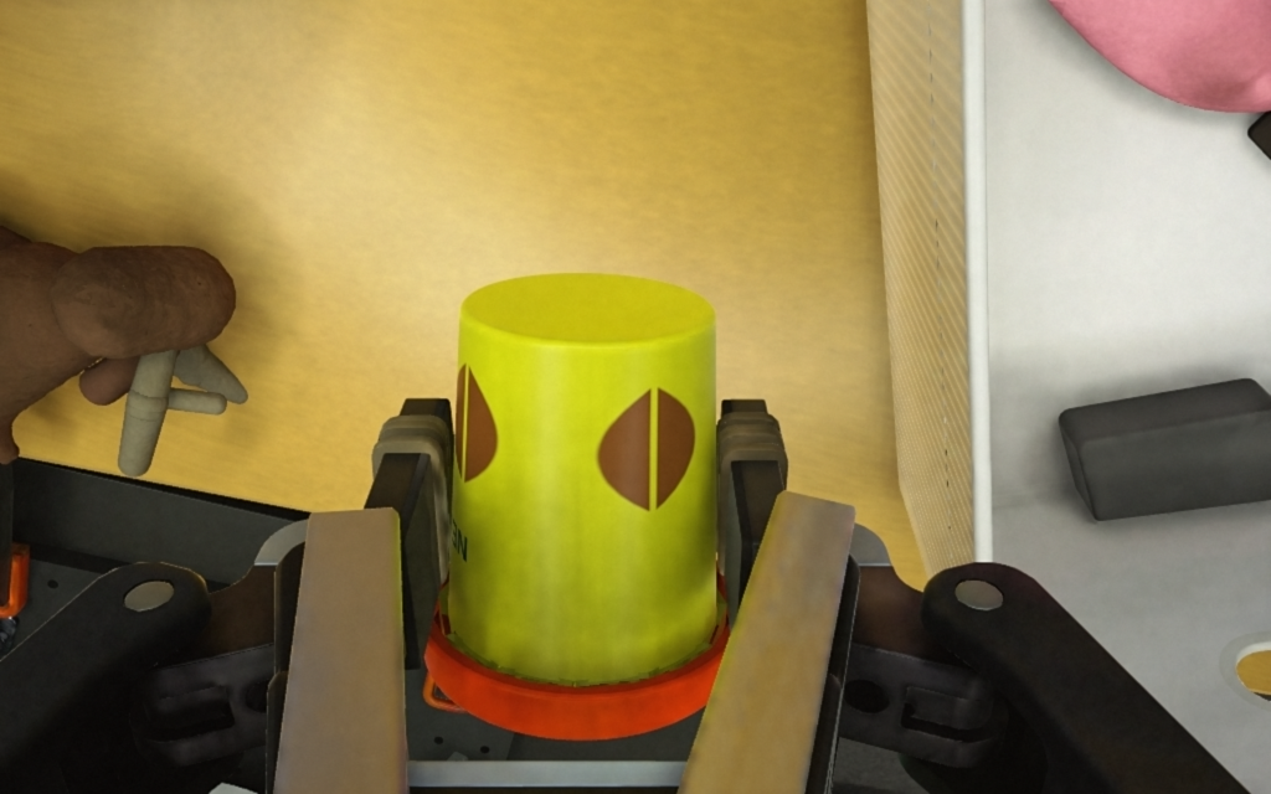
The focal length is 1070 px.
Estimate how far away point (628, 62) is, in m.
0.37
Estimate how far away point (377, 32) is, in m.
0.37
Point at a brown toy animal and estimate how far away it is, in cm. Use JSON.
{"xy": [169, 321], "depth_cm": 36.4}
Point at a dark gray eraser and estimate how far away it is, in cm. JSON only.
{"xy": [1143, 460], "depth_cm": 40.8}
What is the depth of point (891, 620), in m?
0.12
